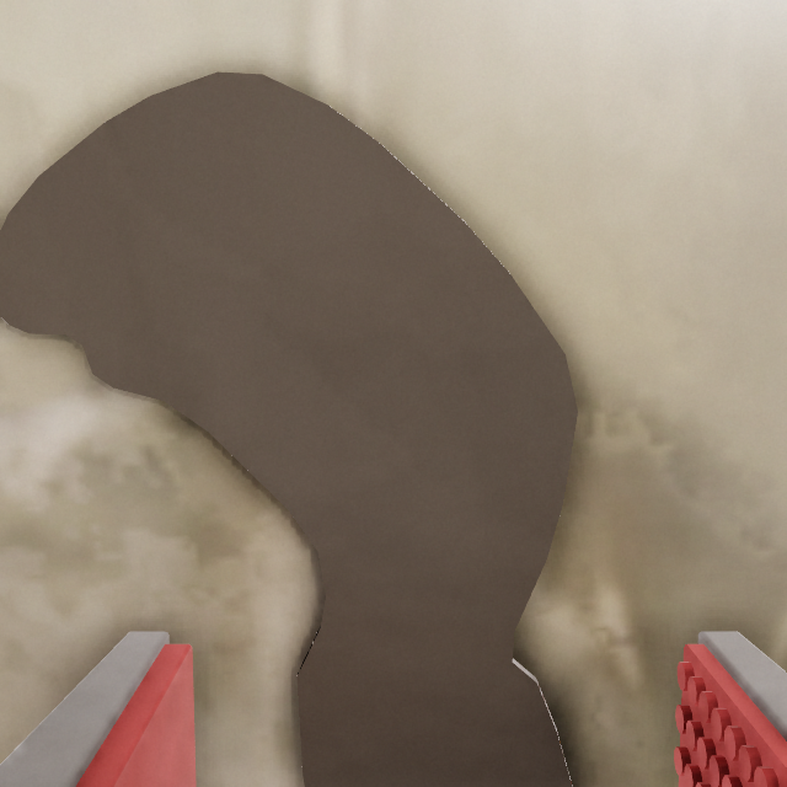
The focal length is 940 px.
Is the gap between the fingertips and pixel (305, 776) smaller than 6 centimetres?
yes
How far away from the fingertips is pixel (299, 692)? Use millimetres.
19 millimetres
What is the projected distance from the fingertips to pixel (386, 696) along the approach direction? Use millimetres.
8 millimetres
